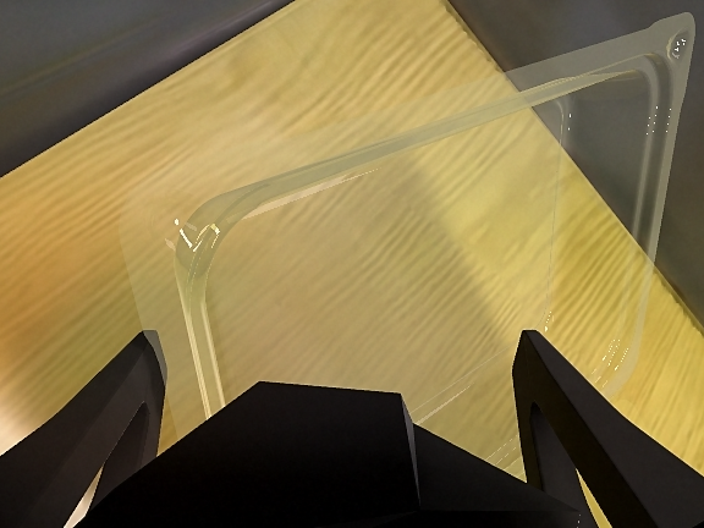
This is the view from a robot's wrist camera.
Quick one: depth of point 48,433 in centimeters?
10.2

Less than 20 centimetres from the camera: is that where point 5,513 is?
yep

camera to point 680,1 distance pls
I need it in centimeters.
32.6

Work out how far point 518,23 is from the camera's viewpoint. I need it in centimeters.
38.4

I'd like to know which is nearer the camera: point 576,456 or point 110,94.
point 576,456

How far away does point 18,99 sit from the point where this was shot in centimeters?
26.1

